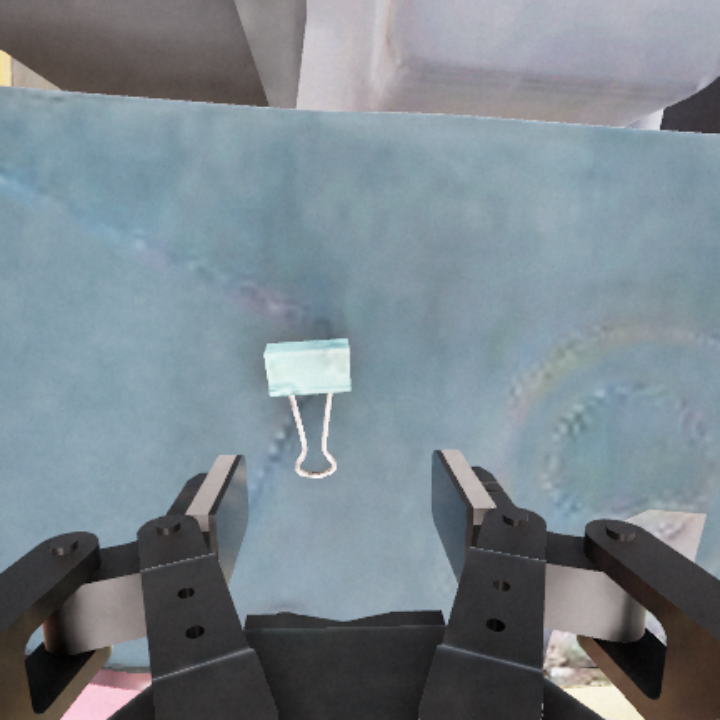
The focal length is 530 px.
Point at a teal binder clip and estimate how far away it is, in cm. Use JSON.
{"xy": [315, 362], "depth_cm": 19.6}
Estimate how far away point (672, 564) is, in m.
0.092
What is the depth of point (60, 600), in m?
0.092
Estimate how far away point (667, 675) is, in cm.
8.4
